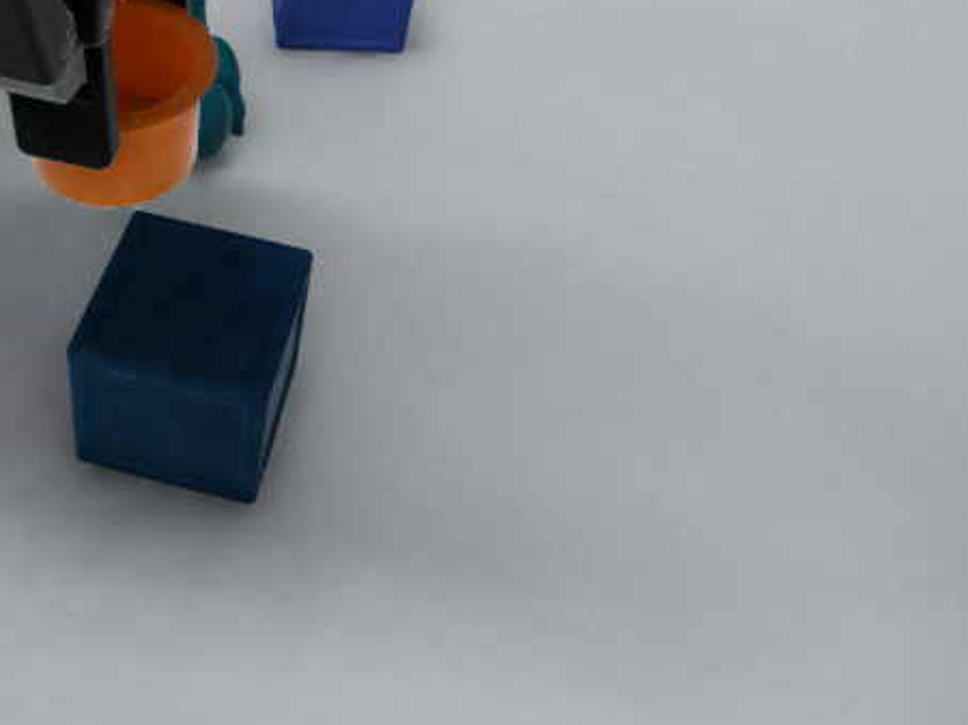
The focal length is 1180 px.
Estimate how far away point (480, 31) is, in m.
0.511
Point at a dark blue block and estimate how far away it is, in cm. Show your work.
Pixel: (211, 349)
Edge pixels: (151, 479), (214, 228)
Size in pixels = √((214 − 151)² + (479 − 228)²) = 259 px
Real size ≈ 7.4 cm
Distance = focal length × real size ÷ size in pixels = 1180 × 7.4 ÷ 259 = 33.7 cm
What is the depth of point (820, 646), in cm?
32.9
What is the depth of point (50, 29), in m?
0.203
